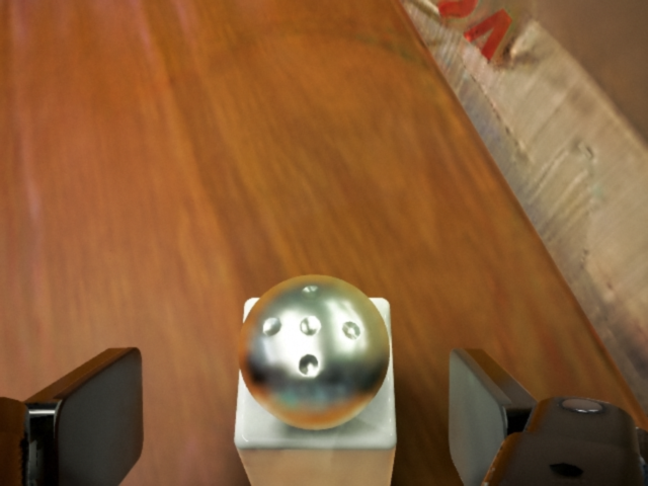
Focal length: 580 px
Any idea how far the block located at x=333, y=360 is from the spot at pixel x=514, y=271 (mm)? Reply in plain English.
Straight-line distance, the block located at x=333, y=360 to the spot at pixel x=514, y=271: 110 mm.
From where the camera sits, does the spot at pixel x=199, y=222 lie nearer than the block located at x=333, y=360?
No
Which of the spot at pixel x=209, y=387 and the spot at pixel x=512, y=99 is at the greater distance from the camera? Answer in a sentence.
Out of the spot at pixel x=209, y=387 and the spot at pixel x=512, y=99, the one further from the camera is the spot at pixel x=512, y=99.
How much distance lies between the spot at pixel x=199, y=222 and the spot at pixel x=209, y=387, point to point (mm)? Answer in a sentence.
The straight-line distance between the spot at pixel x=199, y=222 and the spot at pixel x=209, y=387 is 55 mm.
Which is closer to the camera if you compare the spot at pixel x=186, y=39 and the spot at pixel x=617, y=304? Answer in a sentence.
In the depth comparison of the spot at pixel x=186, y=39 and the spot at pixel x=617, y=304, the closer one is the spot at pixel x=617, y=304.
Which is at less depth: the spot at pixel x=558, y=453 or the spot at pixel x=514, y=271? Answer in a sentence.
Depth-wise, of the spot at pixel x=558, y=453 and the spot at pixel x=514, y=271, the nearer is the spot at pixel x=558, y=453.
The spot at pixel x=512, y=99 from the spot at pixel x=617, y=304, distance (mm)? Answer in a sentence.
The vector from the spot at pixel x=512, y=99 to the spot at pixel x=617, y=304 has a length of 82 mm.
